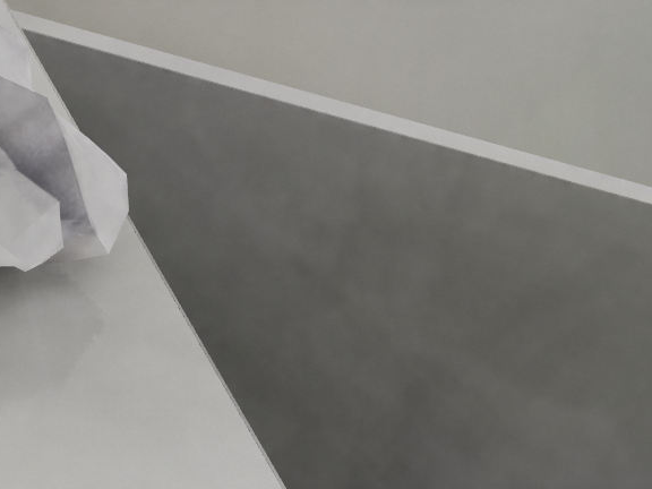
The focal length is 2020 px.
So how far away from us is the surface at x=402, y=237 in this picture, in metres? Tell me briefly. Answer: Its depth is about 0.677m.
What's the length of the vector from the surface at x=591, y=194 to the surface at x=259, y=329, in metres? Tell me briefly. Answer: About 0.126m, straight-line.
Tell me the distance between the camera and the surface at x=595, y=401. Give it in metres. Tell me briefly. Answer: It's about 0.676m away.
